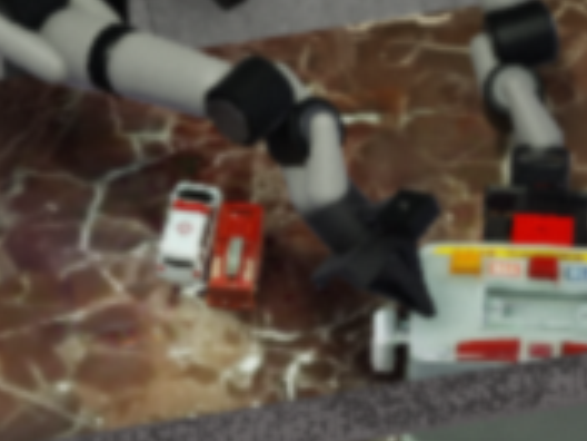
The camera sees the white ambulance near [185, 262] at a depth of 4.6 m.
The camera sees the point at [415, 8] at a depth of 5.7 m.
The distance between the lens and the point at [518, 349] is 4.3 m.
